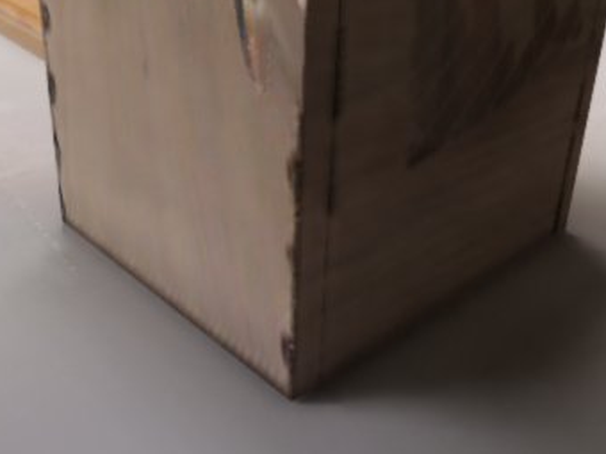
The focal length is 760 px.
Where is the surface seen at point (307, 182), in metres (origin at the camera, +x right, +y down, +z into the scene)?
(0.001, -0.012, 0.206)

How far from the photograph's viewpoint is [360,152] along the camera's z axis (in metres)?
0.217

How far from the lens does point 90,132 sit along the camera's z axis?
11.36 inches

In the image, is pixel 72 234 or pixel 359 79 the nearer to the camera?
pixel 359 79

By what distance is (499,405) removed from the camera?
0.798 feet

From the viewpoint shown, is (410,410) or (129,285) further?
(129,285)

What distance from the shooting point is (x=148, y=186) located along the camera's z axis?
26.7 cm

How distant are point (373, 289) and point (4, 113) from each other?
0.286 m

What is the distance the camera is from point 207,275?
25.6 cm

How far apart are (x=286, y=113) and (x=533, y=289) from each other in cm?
15.0

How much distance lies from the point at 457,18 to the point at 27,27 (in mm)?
402

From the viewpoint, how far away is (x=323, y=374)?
24.8 cm

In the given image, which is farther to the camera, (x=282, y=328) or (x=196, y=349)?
(x=196, y=349)

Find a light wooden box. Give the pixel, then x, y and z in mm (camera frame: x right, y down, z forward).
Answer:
(369, 77), at (19, -41, 207)

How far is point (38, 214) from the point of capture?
340mm

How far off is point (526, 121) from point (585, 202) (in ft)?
0.353

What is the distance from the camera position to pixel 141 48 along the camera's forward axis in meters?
0.242

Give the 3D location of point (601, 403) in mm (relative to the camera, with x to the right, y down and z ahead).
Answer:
(96, 56, 245)
